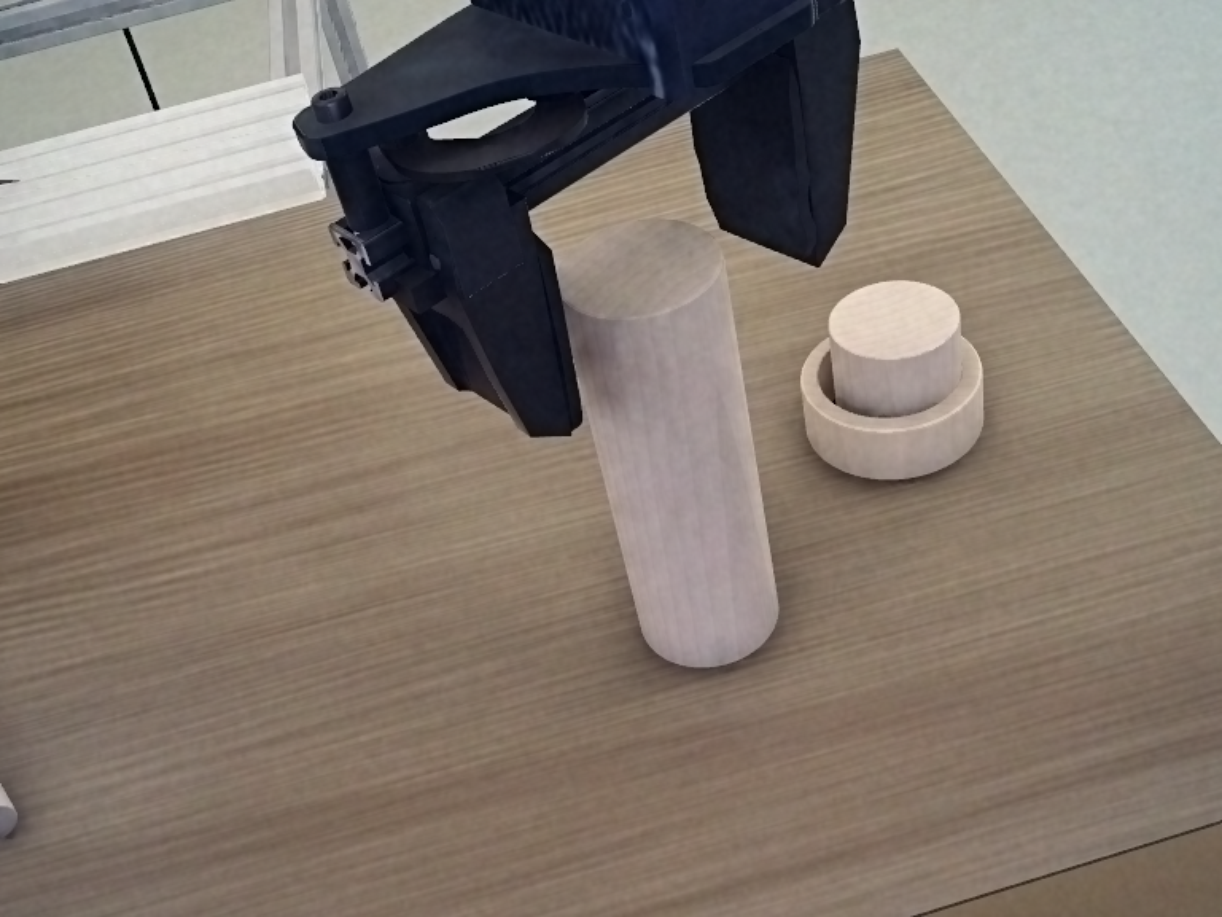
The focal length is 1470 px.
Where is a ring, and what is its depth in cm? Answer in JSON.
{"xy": [887, 444], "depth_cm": 32.7}
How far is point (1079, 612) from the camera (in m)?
0.297
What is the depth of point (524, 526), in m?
0.346
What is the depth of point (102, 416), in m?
0.411
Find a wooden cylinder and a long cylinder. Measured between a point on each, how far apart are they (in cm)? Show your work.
Wooden cylinder: at (869, 327), depth ≈ 32.9 cm
Long cylinder: at (670, 284), depth ≈ 25.0 cm
Difference in the image plane ≈ 4.8 cm
Depth difference = 32.9 − 25.0 = 7.9 cm
Straight-line distance = √(difference in the image plane² + depth difference²) = √(4.8² + 7.9²) = 9.2 cm
